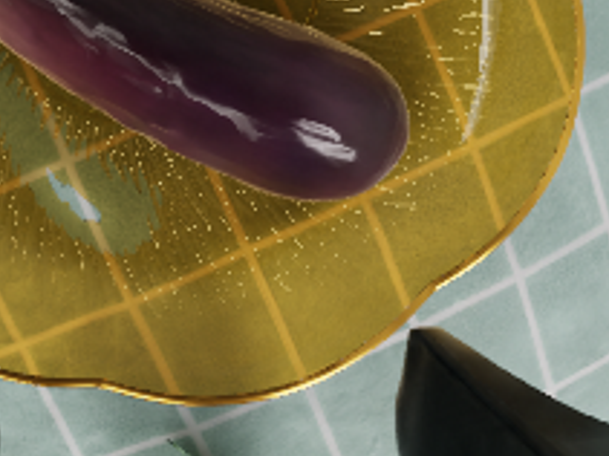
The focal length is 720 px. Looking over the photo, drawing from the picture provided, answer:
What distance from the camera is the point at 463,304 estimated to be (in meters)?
0.23

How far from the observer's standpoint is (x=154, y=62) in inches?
6.33

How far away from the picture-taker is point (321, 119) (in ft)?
0.55

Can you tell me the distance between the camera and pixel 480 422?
0.09 m

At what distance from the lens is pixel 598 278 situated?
0.24 m
